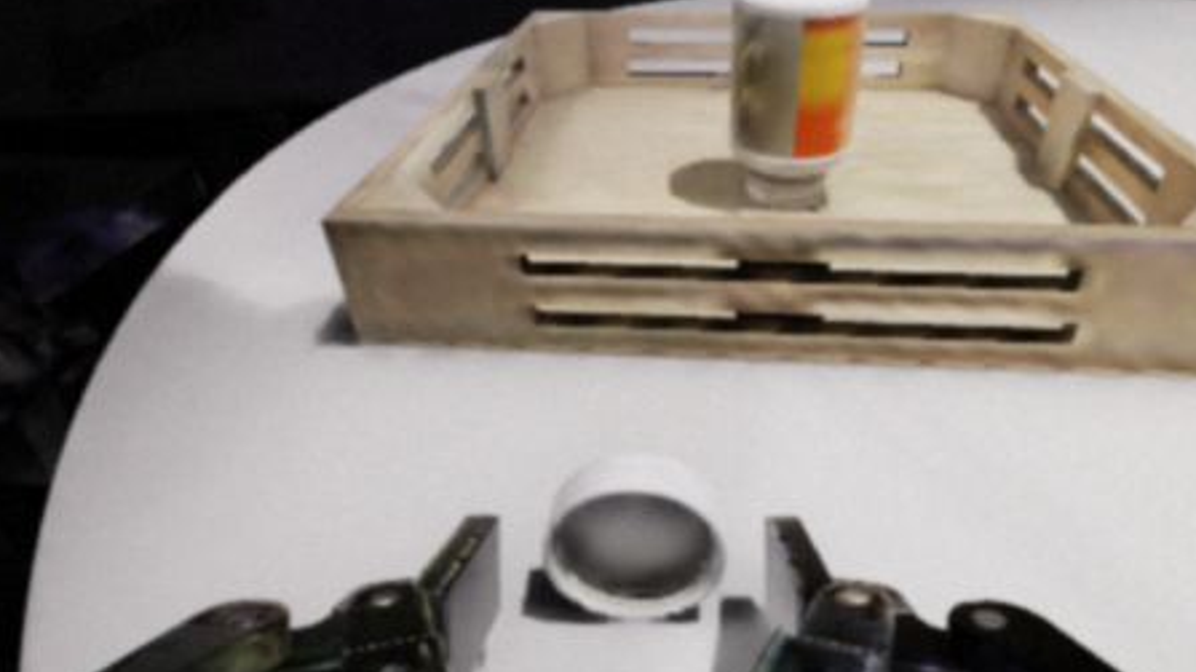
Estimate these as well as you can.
The white lid measures 39 mm across.
Comparing the white lid and the wooden tray, the more distant object is the wooden tray.
